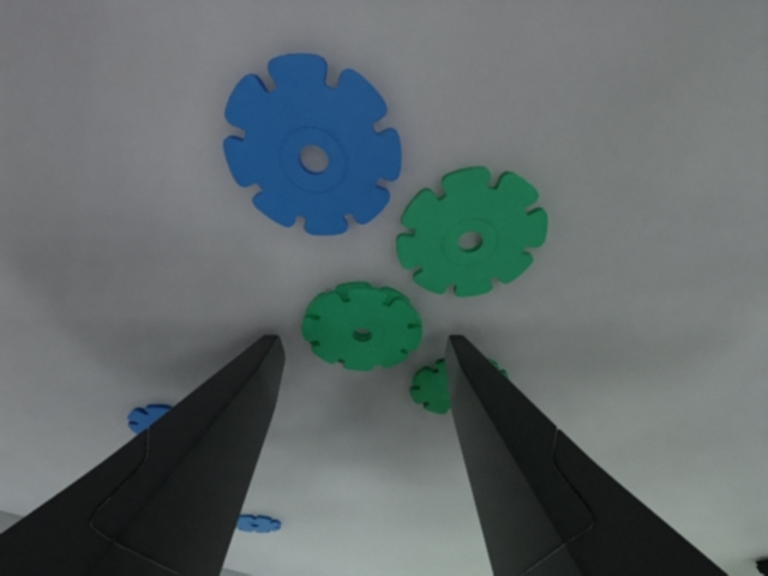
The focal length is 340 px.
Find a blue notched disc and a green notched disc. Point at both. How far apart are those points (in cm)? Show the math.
Blue notched disc: at (253, 526), depth: about 21.6 cm
Green notched disc: at (509, 227), depth: about 7.3 cm
Difference in the image plane: about 20.0 cm
Depth difference = 21.6 - 7.3 = 14.3 cm
Total distance = sqrt(difference in the image plane^2 + depth difference^2) = sqrt(20.0^2 + 14.3^2) = 24.6 cm
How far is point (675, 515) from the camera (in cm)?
20.4
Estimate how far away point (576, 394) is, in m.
0.119
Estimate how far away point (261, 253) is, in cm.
8.0
